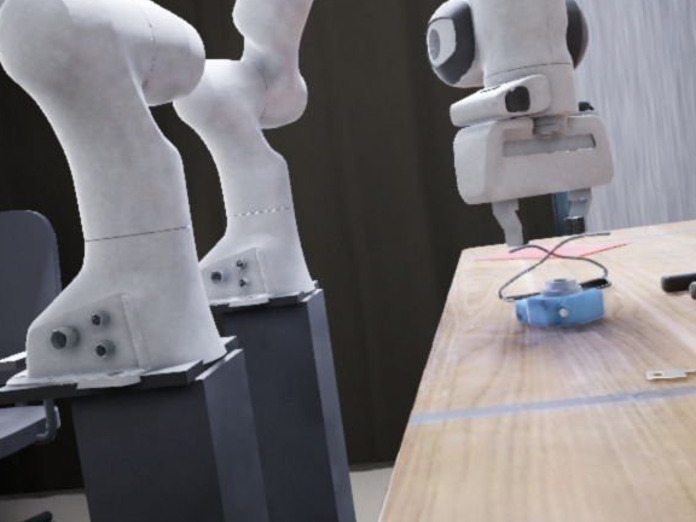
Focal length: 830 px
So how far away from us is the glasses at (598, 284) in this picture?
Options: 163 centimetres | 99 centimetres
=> 99 centimetres
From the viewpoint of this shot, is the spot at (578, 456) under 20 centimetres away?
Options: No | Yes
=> No
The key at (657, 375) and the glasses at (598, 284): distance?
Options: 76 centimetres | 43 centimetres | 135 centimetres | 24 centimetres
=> 43 centimetres
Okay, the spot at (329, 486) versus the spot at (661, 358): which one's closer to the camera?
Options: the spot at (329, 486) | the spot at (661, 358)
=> the spot at (661, 358)
